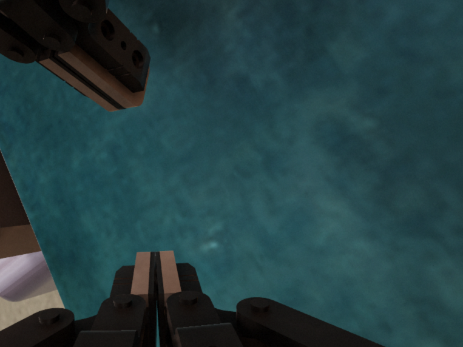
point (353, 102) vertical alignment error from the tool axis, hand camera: up by 64 millimeters
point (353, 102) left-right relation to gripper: right
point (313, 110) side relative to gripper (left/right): right
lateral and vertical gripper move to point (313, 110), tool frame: right by 119 millimeters, up by 58 millimeters
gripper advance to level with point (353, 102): 148 millimeters
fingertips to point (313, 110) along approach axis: 162 millimeters
